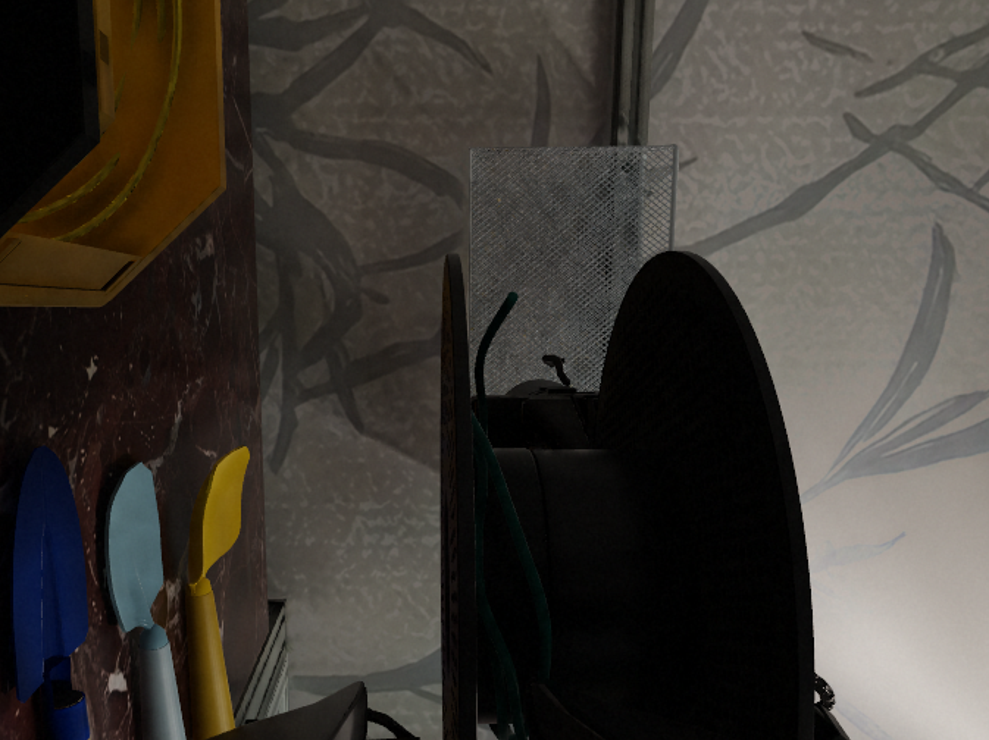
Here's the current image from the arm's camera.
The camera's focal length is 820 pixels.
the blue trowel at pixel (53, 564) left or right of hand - Left
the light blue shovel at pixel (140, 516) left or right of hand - Left
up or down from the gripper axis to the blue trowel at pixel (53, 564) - Down
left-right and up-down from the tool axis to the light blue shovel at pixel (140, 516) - Left by 15 centimeters, then down by 3 centimeters
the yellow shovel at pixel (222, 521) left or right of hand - Left
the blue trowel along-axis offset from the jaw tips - 14 centimeters
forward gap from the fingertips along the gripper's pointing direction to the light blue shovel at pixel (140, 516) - 25 centimeters
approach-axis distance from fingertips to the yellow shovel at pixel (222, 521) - 35 centimeters
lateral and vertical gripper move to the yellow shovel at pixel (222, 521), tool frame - Left by 13 centimeters, then down by 7 centimeters
